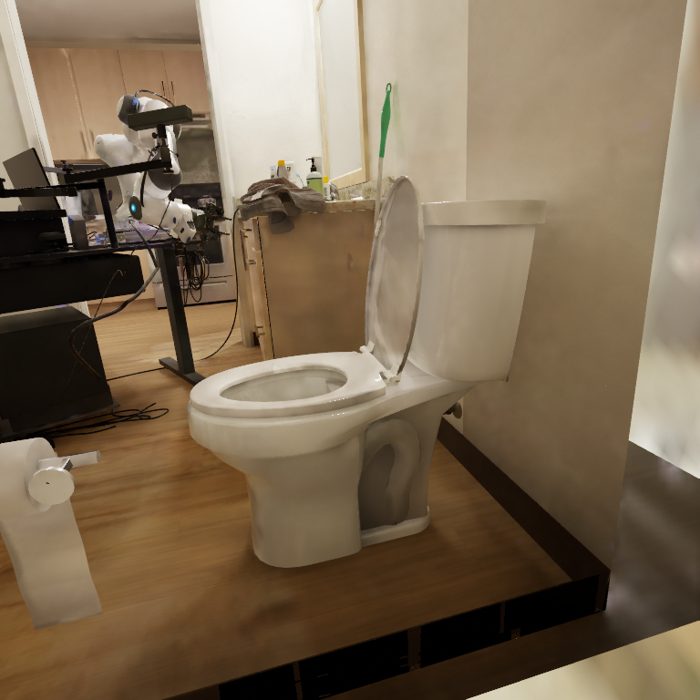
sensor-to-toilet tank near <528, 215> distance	824 millimeters
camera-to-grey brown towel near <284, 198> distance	1792 millimeters
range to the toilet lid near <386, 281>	1106 millimeters
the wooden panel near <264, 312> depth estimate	1709 millimeters
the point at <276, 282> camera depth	1690 millimeters
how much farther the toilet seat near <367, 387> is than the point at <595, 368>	133 millimeters
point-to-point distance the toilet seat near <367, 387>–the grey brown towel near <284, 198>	1112 millimeters
